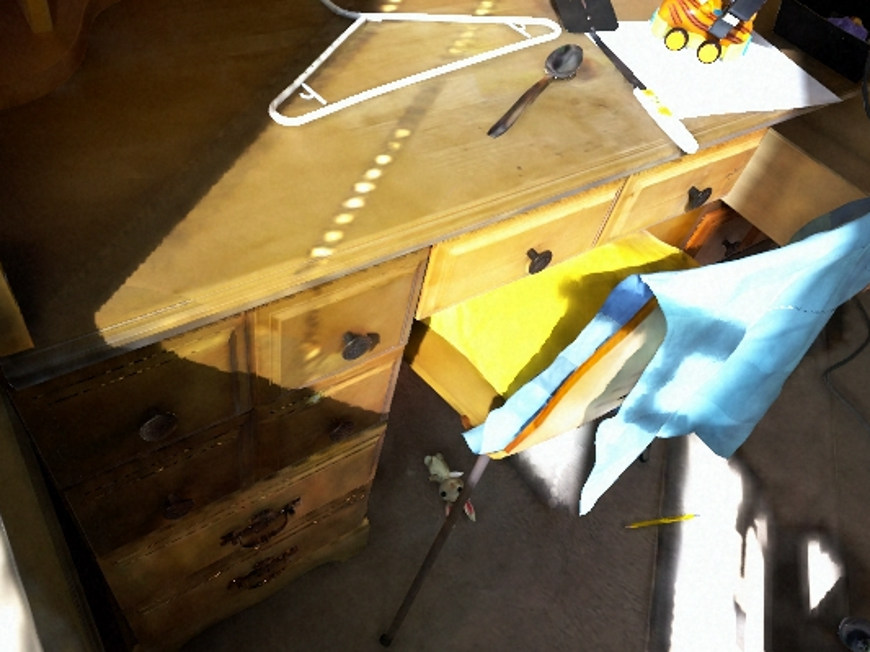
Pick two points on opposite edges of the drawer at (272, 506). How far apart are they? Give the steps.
Actual size ≈ 34.8 cm
Endpoints: (109, 585), (379, 455)
Apparent size = √((379 − 109)² + (585 − 455)²) = 300 px
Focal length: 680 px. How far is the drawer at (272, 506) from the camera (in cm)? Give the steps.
Distance from the camera = focal length × actual size ÷ apparent size = 680 × 34.8 ÷ 300 = 78.9 cm
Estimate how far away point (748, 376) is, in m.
0.723
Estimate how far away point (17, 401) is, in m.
0.479
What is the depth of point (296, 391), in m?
0.695
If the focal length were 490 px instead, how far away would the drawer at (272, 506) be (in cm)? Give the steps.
Distance from the camera = focal length × actual size ÷ apparent size = 490 × 34.8 ÷ 300 = 56.8 cm
